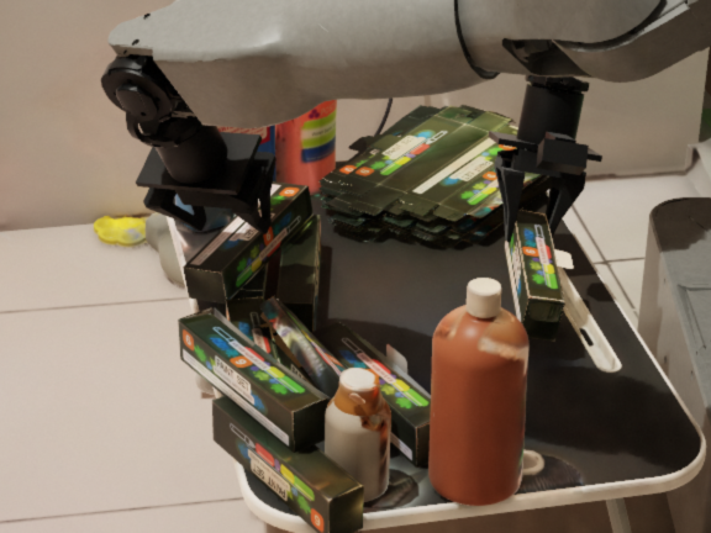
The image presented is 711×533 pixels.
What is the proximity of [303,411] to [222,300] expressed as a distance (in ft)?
0.85

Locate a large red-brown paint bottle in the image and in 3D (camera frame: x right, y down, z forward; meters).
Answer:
(480,420), at (0.100, 0.122, 1.497)

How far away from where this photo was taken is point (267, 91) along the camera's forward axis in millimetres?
1513

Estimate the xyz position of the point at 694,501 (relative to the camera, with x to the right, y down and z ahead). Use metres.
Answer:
(0.316, 0.219, 1.749)

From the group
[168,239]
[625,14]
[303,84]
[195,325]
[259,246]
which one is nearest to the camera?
[625,14]

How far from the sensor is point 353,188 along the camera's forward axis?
195.1 cm

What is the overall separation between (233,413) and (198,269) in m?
0.21

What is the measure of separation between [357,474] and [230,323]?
19.3cm

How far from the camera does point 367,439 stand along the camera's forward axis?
1511 millimetres

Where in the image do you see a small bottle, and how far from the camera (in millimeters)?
[369, 437], 1510 millimeters

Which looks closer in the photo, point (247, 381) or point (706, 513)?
point (247, 381)

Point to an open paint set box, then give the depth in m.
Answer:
[527, 258], 1.764 m

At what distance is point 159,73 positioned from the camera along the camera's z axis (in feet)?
5.16

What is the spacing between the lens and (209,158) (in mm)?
1662

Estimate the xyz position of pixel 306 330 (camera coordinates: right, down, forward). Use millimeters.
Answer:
(-44, 57, 1681)

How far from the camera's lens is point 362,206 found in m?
1.92

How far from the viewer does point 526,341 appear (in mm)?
1494

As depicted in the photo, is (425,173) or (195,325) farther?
(425,173)

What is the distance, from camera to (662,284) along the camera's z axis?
1.93m

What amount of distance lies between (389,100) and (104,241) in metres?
0.41
